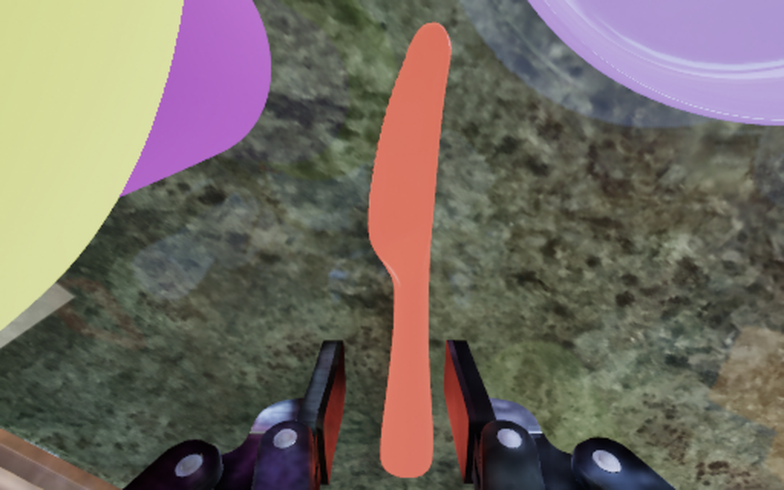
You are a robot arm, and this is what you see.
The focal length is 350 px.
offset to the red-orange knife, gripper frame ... Right 0.004 meters, up 0.048 meters, forward 0.010 meters
